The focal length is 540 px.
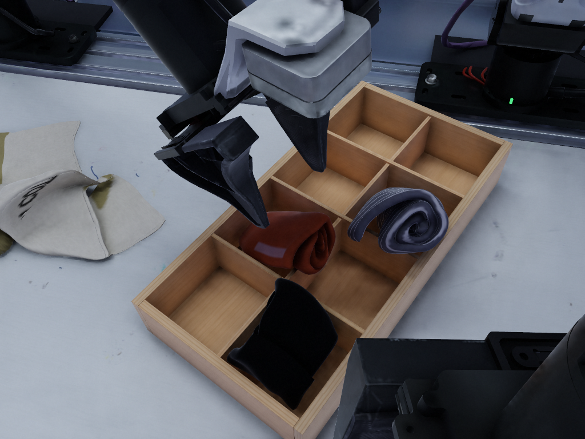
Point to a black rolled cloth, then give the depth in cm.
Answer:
[292,356], 34.9 cm

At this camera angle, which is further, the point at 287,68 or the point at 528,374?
the point at 287,68

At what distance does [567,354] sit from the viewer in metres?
0.13

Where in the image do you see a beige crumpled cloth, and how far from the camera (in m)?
[39,198], 0.493 m

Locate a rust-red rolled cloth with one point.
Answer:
(310, 251)

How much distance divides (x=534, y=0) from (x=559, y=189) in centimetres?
17.9

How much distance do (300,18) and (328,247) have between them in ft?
0.69

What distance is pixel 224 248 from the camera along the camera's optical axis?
17.02 inches

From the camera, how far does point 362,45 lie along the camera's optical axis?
0.22 meters

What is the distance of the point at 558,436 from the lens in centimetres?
12.4

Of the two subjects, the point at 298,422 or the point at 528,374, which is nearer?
the point at 528,374

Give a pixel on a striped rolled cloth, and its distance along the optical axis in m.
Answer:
(399, 208), 0.401 m

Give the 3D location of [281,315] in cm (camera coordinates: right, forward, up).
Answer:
(-0.7, 35.9, -6.3)

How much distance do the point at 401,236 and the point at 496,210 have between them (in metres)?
0.16

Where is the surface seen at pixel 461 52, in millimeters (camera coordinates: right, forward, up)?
(195, 627, 193)

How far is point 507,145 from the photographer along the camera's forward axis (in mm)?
475

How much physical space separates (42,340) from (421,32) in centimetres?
53.8

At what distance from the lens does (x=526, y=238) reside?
1.566ft

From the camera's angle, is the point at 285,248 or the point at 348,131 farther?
the point at 348,131

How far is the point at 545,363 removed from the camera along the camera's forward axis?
0.14m

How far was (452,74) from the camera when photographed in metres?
0.59
